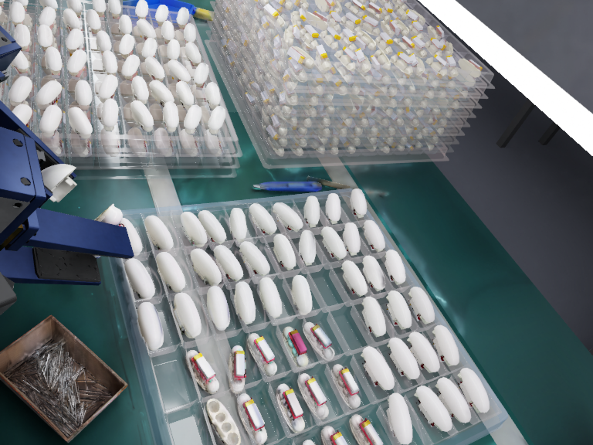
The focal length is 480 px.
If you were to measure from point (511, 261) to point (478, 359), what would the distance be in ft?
0.858

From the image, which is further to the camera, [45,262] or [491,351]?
[491,351]

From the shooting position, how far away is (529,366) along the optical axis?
74.1 centimetres

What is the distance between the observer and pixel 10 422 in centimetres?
49.7

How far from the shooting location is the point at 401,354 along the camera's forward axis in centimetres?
64.3

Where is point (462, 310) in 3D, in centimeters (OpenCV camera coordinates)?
(27.2, 14.4, 78.3)

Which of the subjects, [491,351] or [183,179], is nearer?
[491,351]

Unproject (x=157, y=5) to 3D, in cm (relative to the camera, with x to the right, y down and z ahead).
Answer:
(-35.2, -55.2, 120.9)

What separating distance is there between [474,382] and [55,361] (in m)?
0.527

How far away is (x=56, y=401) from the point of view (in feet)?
1.699

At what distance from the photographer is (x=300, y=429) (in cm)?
56.1

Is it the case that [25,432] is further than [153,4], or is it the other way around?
[153,4]

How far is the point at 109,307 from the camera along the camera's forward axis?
0.616 meters

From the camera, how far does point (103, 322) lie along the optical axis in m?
0.599

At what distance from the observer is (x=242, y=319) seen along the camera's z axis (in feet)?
2.035

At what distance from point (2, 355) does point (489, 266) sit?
0.765m

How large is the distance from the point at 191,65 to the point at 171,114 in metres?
0.228
